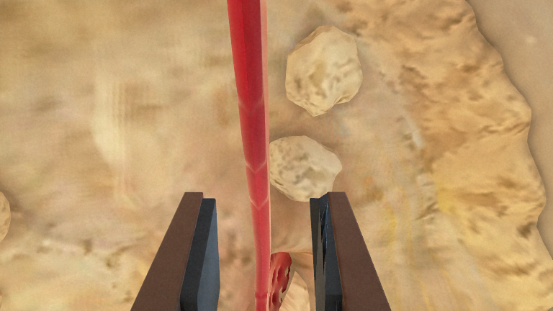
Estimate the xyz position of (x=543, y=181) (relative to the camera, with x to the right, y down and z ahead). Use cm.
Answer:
(12.1, 1.2, 26.9)

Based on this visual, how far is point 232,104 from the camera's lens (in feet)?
0.82

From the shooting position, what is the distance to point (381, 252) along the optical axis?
1.023 feet

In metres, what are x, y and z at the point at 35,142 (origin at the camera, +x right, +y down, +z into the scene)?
(-0.096, -0.005, 0.235)

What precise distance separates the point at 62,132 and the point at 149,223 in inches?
2.21

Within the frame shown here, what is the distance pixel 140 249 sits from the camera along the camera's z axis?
0.896ft

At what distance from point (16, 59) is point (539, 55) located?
19.3 centimetres

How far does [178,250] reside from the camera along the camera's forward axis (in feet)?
0.37

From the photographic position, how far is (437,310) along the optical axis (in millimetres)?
316

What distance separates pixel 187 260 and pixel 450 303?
0.768ft

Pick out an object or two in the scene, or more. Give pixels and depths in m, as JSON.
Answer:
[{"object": "red slotted spoon", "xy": [257, 149], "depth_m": 0.143}]

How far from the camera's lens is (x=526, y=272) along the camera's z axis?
27.9 cm

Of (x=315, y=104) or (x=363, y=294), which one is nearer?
(x=363, y=294)

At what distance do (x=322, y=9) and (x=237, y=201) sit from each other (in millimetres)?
90

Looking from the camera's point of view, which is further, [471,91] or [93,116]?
[471,91]

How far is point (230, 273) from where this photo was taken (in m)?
0.25

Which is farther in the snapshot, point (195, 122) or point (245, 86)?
point (195, 122)

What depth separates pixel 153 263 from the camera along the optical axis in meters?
0.11
